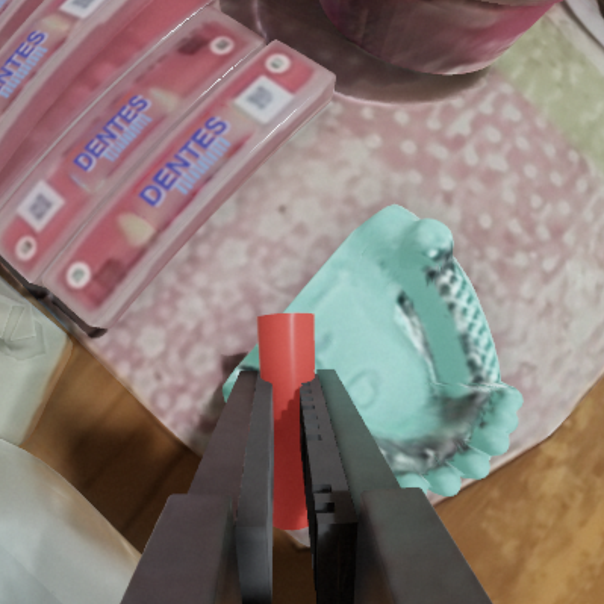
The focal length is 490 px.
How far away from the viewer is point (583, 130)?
14.1 centimetres

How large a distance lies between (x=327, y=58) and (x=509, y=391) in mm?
109

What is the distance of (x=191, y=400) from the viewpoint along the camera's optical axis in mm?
125

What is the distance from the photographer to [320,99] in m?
0.13

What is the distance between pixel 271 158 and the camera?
0.13m

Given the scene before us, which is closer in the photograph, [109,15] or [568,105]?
[109,15]

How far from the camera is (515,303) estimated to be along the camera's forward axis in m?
0.13

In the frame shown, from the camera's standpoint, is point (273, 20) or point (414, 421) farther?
point (273, 20)

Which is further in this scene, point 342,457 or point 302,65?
point 302,65

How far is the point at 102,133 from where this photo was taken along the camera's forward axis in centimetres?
11.9

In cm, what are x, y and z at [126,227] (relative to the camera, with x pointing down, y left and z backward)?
(-1.9, 4.3, -11.6)

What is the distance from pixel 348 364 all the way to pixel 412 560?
0.300ft

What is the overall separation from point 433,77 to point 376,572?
14.5 cm

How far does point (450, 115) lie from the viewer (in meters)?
0.14

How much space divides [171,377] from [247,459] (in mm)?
74

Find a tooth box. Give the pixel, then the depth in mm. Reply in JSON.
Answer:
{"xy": [41, 53], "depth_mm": 108}

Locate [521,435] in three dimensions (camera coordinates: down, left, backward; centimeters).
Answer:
(3.7, -6.4, -12.8)

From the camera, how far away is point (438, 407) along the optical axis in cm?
11.7
